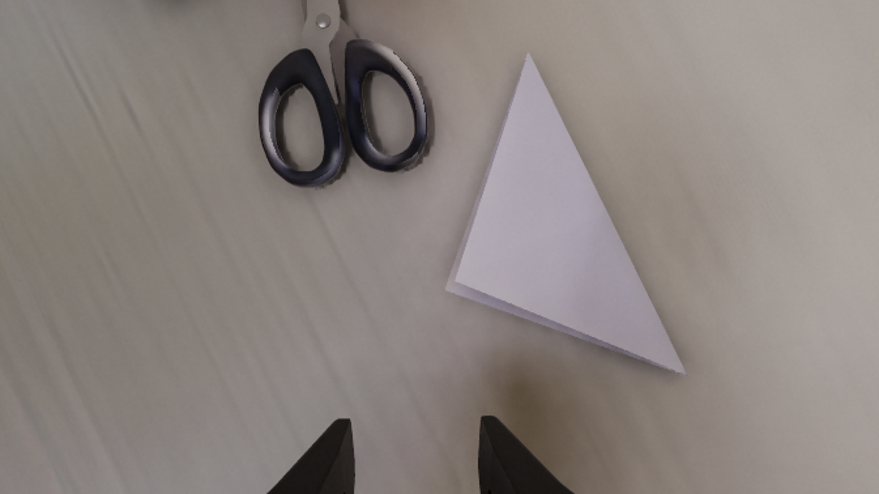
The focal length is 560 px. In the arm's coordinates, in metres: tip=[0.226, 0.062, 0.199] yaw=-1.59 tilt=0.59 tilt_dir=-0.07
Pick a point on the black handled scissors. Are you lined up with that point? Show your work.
Black handled scissors: at (321, 18)
Where the gripper would land: (408, 402)
Offset right in the picture ≈ -0.031 m
Offset up in the picture ≈ 0.146 m
Picture right, in the arm's axes = (cos(yaw), sin(yaw)) = (cos(-1.59), sin(-1.59)) = (-0.019, -1.000)
Picture up, in the arm's axes = (-sin(yaw), cos(yaw)) = (1.000, -0.019)
Move = offset right × picture right + offset up × picture up = -0.031 × (-0.019, -1.000) + 0.146 × (1.000, -0.019) = (0.147, 0.028) m
Target = tip + move = (0.226, 0.062) + (0.147, 0.028) = (0.373, 0.090) m
Distance to move = √(0.147² + 0.028²) = 0.150 m
Lined up (within 0.02 m)? 0.150 ≥ 0.02, so no
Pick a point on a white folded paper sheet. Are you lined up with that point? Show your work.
White folded paper sheet: at (540, 222)
Where the gripper would land: (408, 402)
Offset right in the picture ≈ 0.050 m
Offset up in the picture ≈ 0.066 m
Picture right, in the arm's axes = (cos(yaw), sin(yaw)) = (cos(-1.59), sin(-1.59)) = (-0.019, -1.000)
Picture up, in the arm's axes = (-sin(yaw), cos(yaw)) = (1.000, -0.019)
Move = offset right × picture right + offset up × picture up = 0.050 × (-0.019, -1.000) + 0.066 × (1.000, -0.019) = (0.065, -0.051) m
Target = tip + move = (0.226, 0.062) + (0.065, -0.051) = (0.291, 0.011) m
Distance to move = √(0.065² + (-0.051)²) = 0.083 m
Lined up (within 0.02 m)? 0.083 ≥ 0.02, so no
